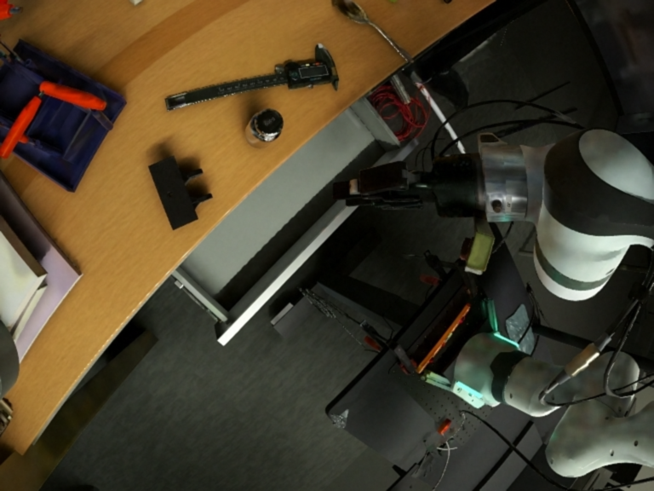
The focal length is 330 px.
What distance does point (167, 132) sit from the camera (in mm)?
346

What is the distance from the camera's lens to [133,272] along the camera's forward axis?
345mm

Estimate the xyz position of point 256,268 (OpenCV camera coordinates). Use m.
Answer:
(-0.140, 0.045, 0.645)

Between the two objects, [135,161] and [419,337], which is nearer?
[135,161]

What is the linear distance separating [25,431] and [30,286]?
27.5 centimetres

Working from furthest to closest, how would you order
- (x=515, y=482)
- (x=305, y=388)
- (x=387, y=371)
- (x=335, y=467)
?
(x=335, y=467) → (x=305, y=388) → (x=515, y=482) → (x=387, y=371)

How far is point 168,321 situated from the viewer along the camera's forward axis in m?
1.220

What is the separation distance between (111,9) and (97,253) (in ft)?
1.061

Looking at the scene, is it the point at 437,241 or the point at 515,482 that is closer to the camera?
the point at 515,482

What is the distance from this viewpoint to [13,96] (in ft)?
0.821

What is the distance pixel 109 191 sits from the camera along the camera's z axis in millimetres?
326

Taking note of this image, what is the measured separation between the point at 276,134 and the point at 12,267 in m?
0.321

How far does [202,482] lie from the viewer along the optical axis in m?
1.309

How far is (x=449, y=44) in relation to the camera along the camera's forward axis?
1.211m

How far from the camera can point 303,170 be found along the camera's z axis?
664 mm

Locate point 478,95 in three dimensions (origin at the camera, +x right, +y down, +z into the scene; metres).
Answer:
(0.943, -0.938, 1.761)

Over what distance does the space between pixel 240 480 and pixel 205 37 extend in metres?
1.853
